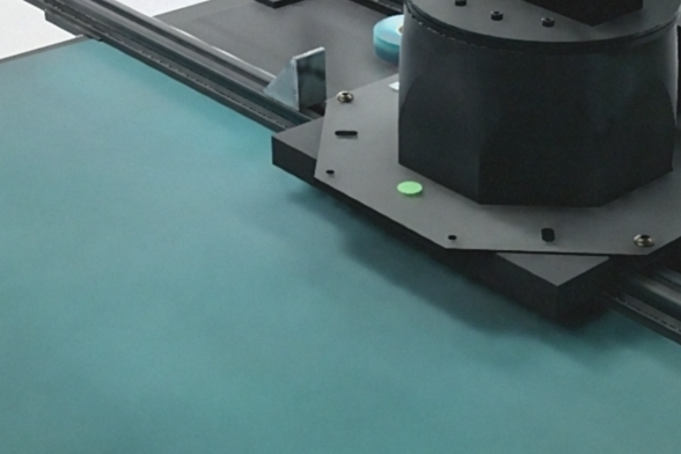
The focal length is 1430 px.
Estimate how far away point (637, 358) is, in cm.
57.1
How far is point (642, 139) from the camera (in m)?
0.626
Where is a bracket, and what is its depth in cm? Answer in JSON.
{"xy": [310, 74], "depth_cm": 72.4}
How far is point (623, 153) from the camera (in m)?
0.620
